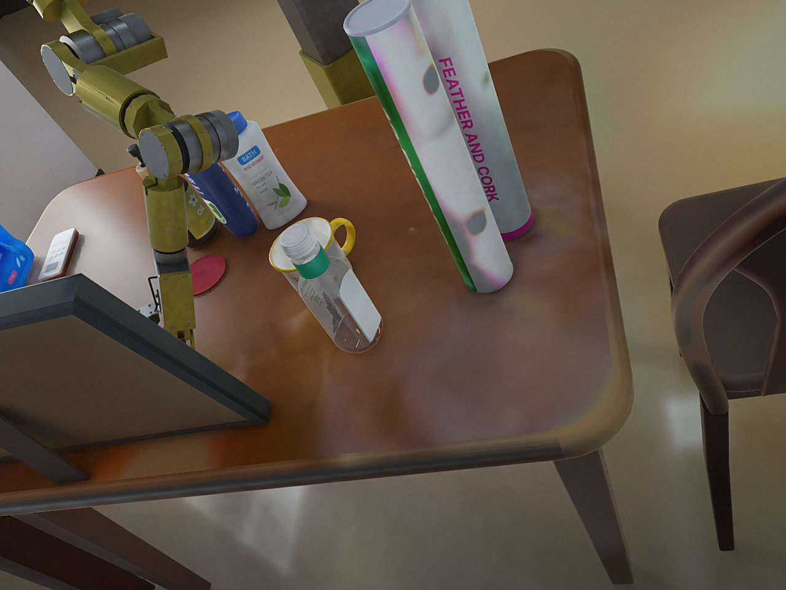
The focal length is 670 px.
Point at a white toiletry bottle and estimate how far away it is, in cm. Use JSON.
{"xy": [282, 194], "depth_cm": 112.5}
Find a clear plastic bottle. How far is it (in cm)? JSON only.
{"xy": [324, 281], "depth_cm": 81.5}
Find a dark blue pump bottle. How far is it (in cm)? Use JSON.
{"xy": [235, 206], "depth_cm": 113.6}
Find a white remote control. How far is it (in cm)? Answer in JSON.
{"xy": [58, 246], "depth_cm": 137.0}
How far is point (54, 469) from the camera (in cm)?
93.1
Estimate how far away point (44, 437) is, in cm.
94.8
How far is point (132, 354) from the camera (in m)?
0.71
